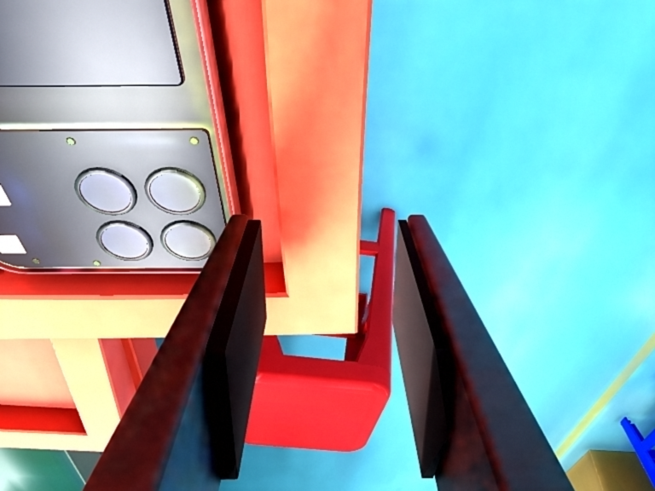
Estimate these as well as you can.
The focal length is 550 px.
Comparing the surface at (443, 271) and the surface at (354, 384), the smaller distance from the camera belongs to the surface at (443, 271).
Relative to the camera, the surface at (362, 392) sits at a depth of 97.6 centimeters.
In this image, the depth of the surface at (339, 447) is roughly 113.7 centimeters.
